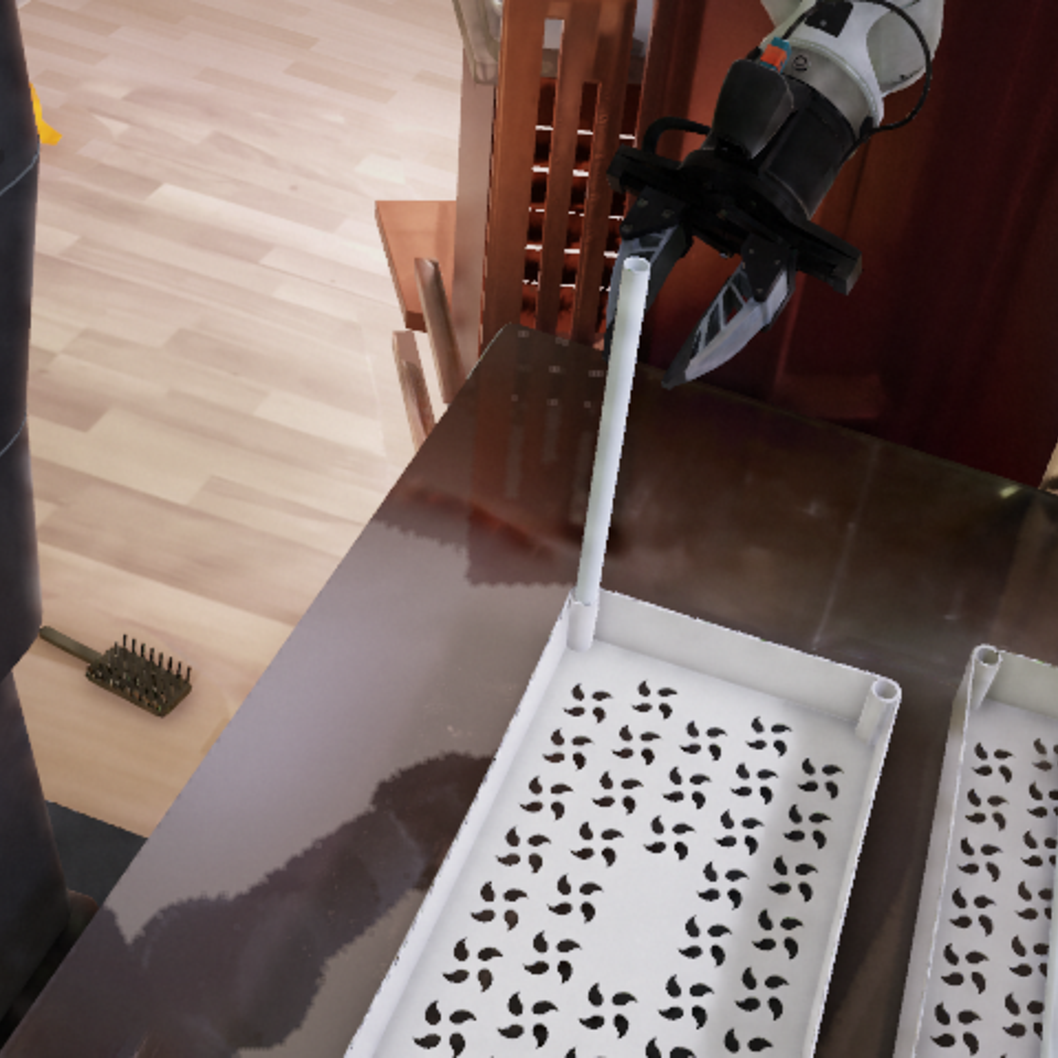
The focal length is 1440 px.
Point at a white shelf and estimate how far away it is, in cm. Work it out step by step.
Position in the image: (638, 942)
Edge pixels: (465, 819), (839, 937)
Size in the image = sqrt((839 - 465)^2 + (937 - 819)^2) = 392 px
Real size ≈ 20.7 cm
Distance = focal length * real size / size in the image = 1440 * 20.7 / 392 = 76.0 cm
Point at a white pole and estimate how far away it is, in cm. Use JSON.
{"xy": [609, 439], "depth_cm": 75.4}
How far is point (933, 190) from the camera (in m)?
1.068
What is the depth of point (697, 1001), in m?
0.723
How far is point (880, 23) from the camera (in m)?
0.777
